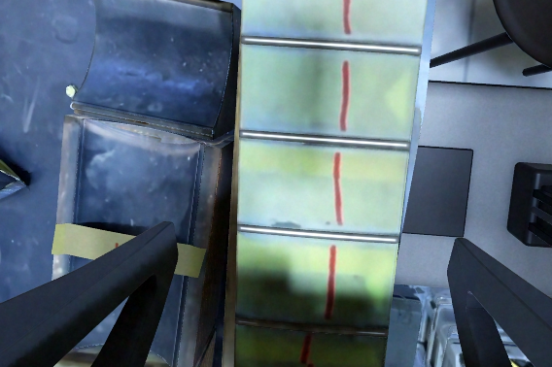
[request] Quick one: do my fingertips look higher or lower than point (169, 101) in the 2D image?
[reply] The fingertips are lower in the 2D image.
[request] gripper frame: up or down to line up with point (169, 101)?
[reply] Go up.
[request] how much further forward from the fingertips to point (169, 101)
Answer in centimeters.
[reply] Approximately 6.5 centimeters.
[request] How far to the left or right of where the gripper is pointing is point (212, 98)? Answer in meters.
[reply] About 0.046 meters to the left, I think.
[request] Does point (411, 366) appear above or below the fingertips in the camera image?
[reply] In the camera image, point (411, 366) is below the fingertips.
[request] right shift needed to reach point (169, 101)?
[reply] No.
